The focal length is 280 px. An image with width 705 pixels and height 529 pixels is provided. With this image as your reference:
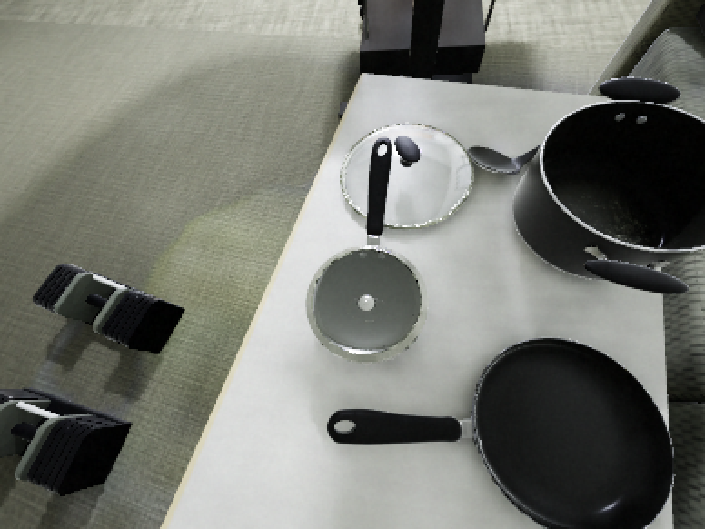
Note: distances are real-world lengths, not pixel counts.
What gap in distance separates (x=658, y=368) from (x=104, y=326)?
3.947ft

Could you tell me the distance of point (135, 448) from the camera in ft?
2.50

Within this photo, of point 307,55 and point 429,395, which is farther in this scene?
point 307,55

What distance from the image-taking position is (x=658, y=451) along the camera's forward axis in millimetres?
273

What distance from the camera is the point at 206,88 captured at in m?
1.45

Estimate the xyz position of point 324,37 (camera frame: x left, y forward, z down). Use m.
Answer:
(0.135, 1.514, -1.105)

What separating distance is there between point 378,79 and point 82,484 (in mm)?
1226

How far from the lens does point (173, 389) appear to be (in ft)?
2.70

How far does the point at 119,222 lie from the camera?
1142 mm

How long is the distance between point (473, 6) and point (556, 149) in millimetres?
1029

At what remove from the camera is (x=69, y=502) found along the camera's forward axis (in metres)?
0.72

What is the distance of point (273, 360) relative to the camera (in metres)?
0.39

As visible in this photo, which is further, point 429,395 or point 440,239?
point 440,239

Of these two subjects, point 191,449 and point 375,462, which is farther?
point 191,449

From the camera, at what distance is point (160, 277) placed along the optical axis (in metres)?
1.01

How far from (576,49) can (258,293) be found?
5.444 feet

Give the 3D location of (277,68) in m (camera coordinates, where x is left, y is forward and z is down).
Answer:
(0.359, 1.451, -0.920)

